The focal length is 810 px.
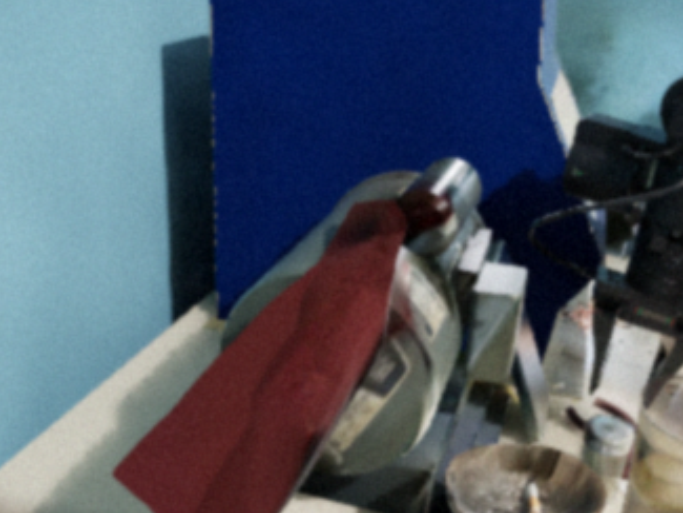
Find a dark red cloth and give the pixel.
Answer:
[177,467]

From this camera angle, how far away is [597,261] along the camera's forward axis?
756 millimetres

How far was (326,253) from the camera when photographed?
53.8 centimetres

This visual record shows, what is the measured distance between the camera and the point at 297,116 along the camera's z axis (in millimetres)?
801

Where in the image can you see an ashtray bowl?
[484,493]

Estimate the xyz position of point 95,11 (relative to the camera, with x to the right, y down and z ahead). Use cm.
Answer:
(-23.7, -24.4, 74.6)

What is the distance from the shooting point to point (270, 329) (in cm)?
46.8

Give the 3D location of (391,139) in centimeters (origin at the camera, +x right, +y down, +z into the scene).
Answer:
(5.0, -11.2, 77.9)

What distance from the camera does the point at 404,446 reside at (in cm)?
54.9

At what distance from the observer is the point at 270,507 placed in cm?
37.9

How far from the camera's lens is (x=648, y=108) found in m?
1.138

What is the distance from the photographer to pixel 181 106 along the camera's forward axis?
947 mm

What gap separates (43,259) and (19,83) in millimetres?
172
